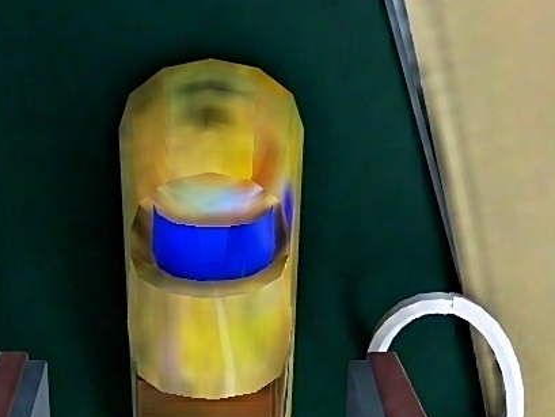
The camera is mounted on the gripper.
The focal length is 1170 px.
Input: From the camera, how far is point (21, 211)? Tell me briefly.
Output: Close to 195 millimetres.
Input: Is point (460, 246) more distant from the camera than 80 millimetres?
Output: yep
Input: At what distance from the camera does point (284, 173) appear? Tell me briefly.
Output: 168 millimetres from the camera.
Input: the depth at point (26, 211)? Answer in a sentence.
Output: The camera is 195 millimetres from point (26, 211).
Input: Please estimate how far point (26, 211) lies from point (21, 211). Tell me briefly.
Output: Roughly 1 millimetre.
